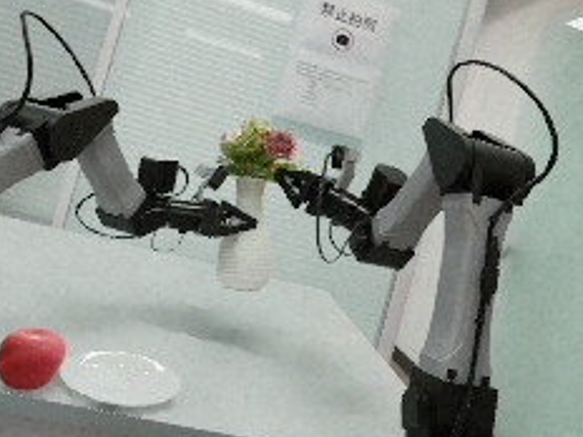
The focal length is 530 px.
- I want to know how far the red apple at [28, 370] is from the camera.
- Roughly 627 mm from the viewpoint.
- Quick one: depth of pixel [121, 287]?
- Somewhere near 1159 mm.
- need distance the red apple at [28, 370] to the white vase at [250, 264]
- It's about 400 mm.
